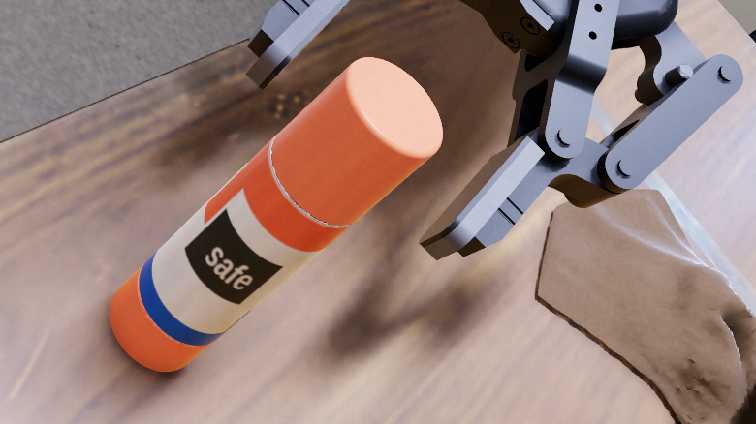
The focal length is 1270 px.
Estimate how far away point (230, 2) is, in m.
2.000
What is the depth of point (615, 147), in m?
0.350
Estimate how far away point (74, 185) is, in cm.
35.1
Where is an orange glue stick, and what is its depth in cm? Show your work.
Location: (198, 271)
Edge pixels: (186, 222), (256, 305)
Apparent span = √((256 − 186)² + (305 − 222)²) = 109 px
Real span ≈ 2.7 cm
Depth = focal length × real span / apparent span = 1270 × 2.7 / 109 = 31.5 cm
